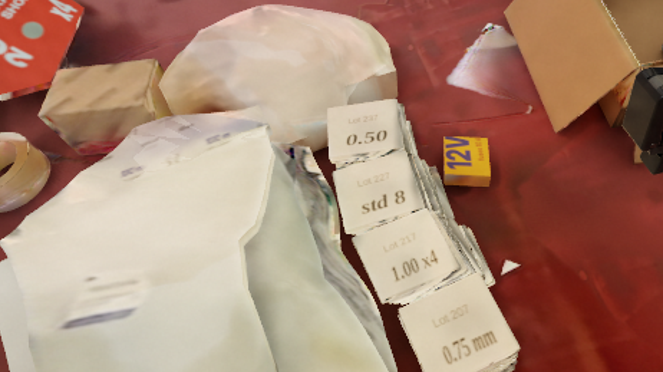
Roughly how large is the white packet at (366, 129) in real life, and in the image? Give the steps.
Real size ≈ 8.7 cm
Opposite edges: (328, 134), (400, 125)
Size in the image = √((400 - 328)² + (134 - 125)²) = 73 px
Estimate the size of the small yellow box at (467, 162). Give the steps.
Real size ≈ 6.4 cm
Opposite edges: (467, 138), (467, 184)
Size in the image = 184 - 138 = 46 px
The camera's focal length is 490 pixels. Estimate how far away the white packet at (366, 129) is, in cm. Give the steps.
Depth = focal length × real size / size in the image = 490 × 8.7 / 73 = 58.4 cm
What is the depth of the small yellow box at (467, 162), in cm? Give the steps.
Depth = focal length × real size / size in the image = 490 × 6.4 / 46 = 68.2 cm
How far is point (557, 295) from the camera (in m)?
0.571
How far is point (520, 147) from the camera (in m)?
0.682
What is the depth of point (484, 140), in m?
0.661
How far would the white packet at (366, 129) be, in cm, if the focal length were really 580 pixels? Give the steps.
Depth = focal length × real size / size in the image = 580 × 8.7 / 73 = 69.1 cm
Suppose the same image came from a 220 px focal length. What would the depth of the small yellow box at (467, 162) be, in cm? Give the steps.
Depth = focal length × real size / size in the image = 220 × 6.4 / 46 = 30.6 cm
